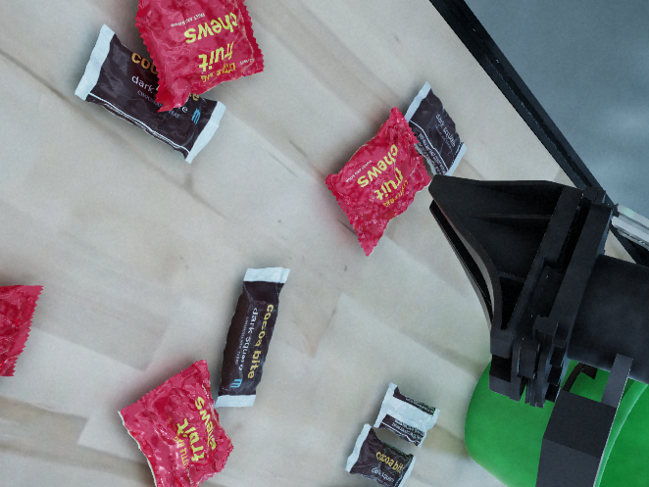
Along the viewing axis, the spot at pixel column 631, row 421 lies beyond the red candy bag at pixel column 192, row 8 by 37.0cm.
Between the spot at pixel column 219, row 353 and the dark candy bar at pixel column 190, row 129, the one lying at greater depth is the spot at pixel column 219, row 353.
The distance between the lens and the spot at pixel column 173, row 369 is 49.6cm.
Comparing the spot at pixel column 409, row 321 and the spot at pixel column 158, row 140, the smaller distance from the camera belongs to the spot at pixel column 158, row 140.
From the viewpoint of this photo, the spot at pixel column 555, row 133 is 73.3cm away.
